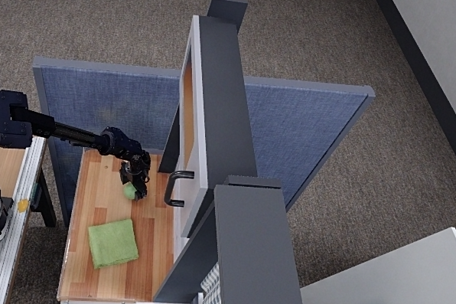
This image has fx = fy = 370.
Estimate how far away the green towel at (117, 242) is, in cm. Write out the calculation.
Physical size ≈ 10.4 cm
Edges: (90, 248), (134, 239)
Size in pixels = √((134 − 90)² + (248 − 239)²) = 45 px
Depth = focal length × physical size ÷ size in pixels = 370 × 10.4 ÷ 45 = 85.5 cm
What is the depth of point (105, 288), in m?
0.819
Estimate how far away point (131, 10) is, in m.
2.248
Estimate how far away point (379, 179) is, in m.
1.781
